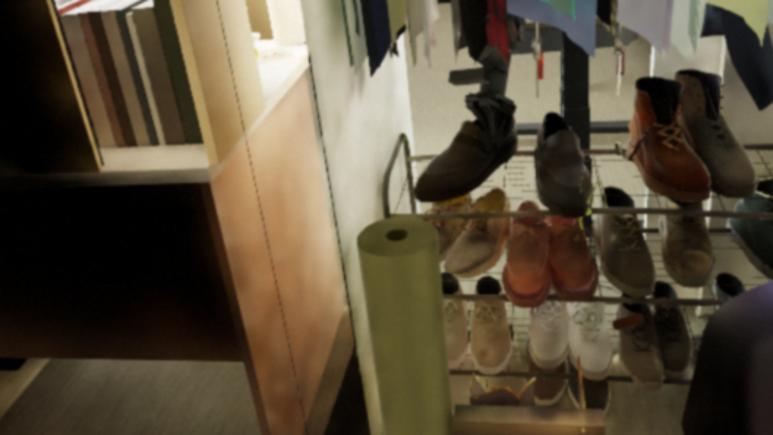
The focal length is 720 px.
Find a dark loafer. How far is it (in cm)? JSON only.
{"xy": [480, 150], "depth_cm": 153.9}
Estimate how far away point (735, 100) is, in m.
1.606
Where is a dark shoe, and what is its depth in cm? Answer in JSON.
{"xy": [663, 317], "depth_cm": 162.1}
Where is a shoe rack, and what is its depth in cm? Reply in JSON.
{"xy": [385, 180], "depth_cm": 147.2}
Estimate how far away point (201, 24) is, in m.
1.163
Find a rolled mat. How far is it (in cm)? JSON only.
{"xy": [409, 243], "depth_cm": 121.7}
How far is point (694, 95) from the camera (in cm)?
147.2
